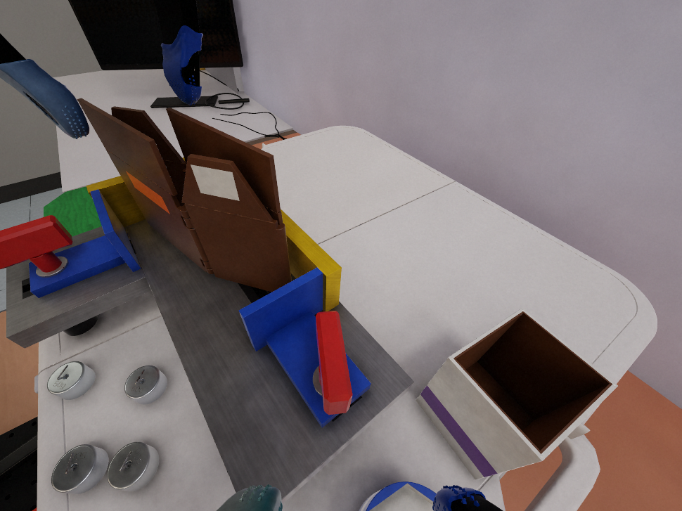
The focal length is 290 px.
Before approaching the point at 387,301, the arm must first move 5 centimeters to the right and 1 centimeter up.
The axial distance from the jaws to the jig at 318,377 is 8 centimeters.
The along-axis distance from the fingertips to the metal weight at 81,381 works out to 13 centimeters.
Taken left-right from the claw, the jig at 318,377 is located 1 centimeter to the left.
The point at 351,340 sits 11 centimeters from the gripper's fingertips.
Relative to the end effector, the box at 524,403 falls on the right.
